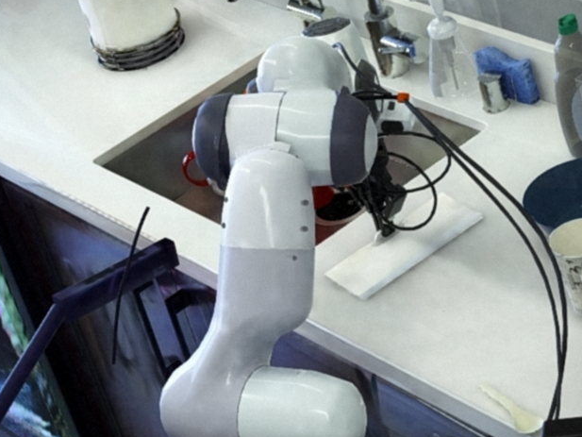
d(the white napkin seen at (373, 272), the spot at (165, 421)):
67 centimetres.
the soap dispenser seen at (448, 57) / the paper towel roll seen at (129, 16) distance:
66 centimetres.
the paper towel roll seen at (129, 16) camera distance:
373 centimetres.
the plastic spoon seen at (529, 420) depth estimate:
269 centimetres.
